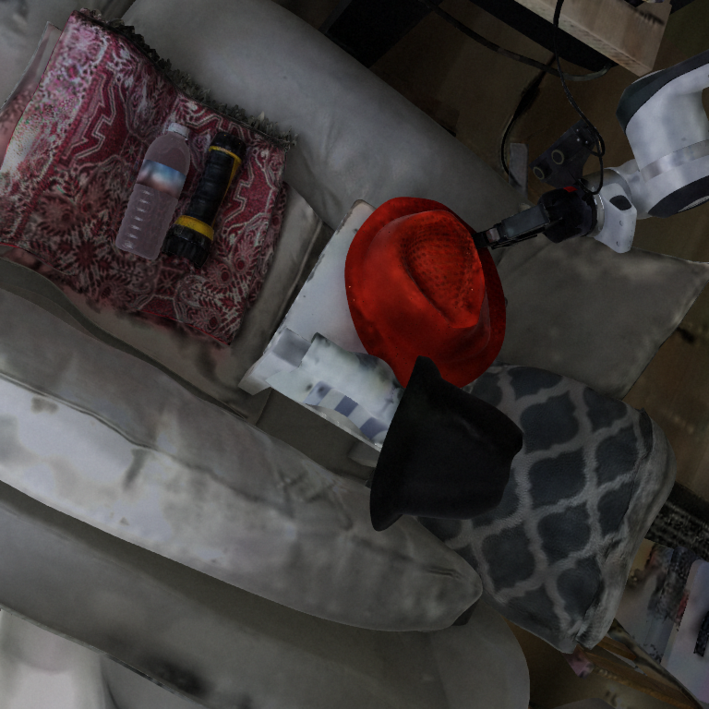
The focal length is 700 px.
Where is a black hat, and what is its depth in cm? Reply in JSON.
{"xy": [457, 446], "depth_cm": 69.6}
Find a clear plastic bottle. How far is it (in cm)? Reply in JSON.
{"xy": [168, 167], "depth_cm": 98.6}
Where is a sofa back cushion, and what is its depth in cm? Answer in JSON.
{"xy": [134, 460], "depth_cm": 78.4}
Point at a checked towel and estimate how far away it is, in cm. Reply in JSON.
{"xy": [330, 371], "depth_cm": 68.0}
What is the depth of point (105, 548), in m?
0.831
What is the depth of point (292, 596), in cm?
84.3
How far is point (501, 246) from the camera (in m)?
0.996
